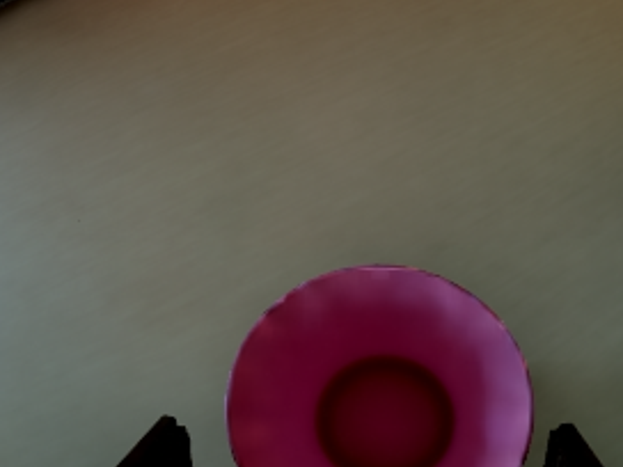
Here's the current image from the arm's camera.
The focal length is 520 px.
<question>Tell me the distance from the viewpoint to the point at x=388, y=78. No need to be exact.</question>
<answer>26 centimeters</answer>
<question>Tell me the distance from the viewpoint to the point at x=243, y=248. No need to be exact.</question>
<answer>24 centimeters</answer>
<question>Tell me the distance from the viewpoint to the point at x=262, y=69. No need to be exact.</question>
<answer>28 centimeters</answer>
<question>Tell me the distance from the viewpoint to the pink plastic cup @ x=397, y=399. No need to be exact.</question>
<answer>20 centimeters</answer>
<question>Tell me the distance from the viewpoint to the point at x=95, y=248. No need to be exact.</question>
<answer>25 centimeters</answer>
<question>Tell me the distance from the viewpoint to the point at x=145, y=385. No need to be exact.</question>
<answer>22 centimeters</answer>
